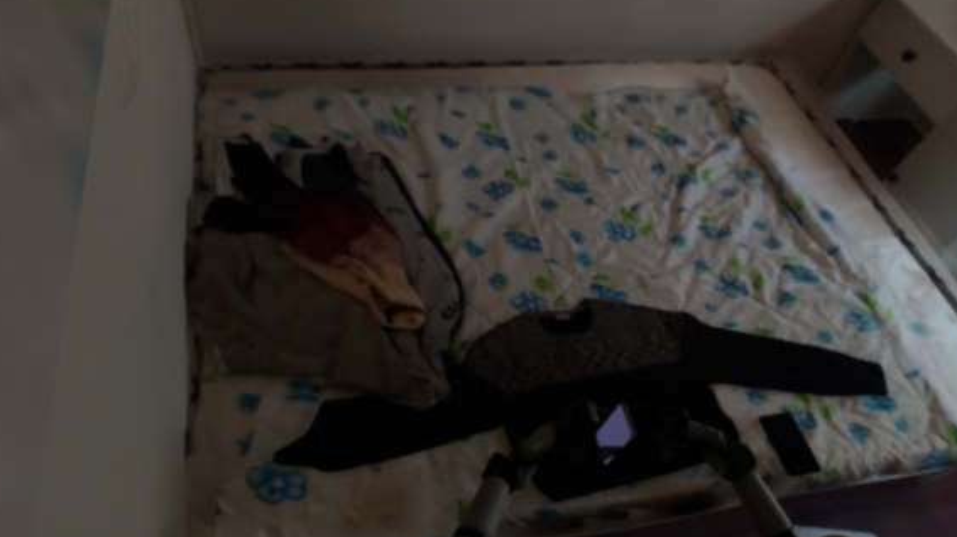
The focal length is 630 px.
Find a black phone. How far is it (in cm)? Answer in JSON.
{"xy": [797, 446], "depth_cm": 143.4}
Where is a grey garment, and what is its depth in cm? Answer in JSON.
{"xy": [432, 372], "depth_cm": 138.9}
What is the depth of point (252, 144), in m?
1.74
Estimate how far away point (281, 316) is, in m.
1.40
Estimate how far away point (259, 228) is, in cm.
152.4
